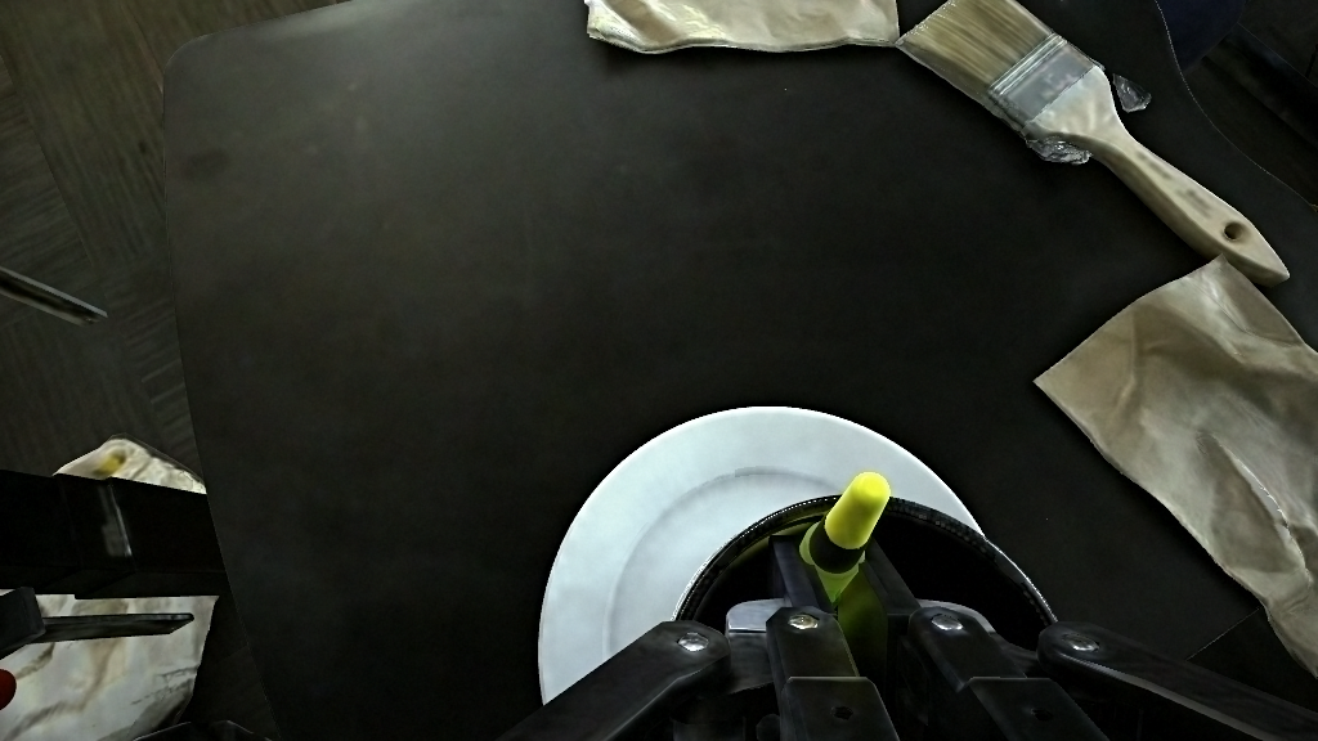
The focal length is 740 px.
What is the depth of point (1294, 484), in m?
0.314
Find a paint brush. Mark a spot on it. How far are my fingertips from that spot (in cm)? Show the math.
Where the fingertips would meet: pixel (818, 576), depth ≈ 16.5 cm
Paint brush: pixel (1059, 84), depth ≈ 35.7 cm
Forward = object depth - fingertip depth = 35.7 - 16.5 = 19.2 cm
Right of the fingertips ≈ 15.9 cm
Down from the fingertips ≈ -18.5 cm
Distance = √(forward² + right² + down²) = √(19.2² + 15.9² + (-18.5)²) = 31.0 cm
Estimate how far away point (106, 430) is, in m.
1.057
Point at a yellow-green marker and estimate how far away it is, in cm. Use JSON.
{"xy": [847, 533], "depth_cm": 12.9}
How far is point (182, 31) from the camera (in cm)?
124.8
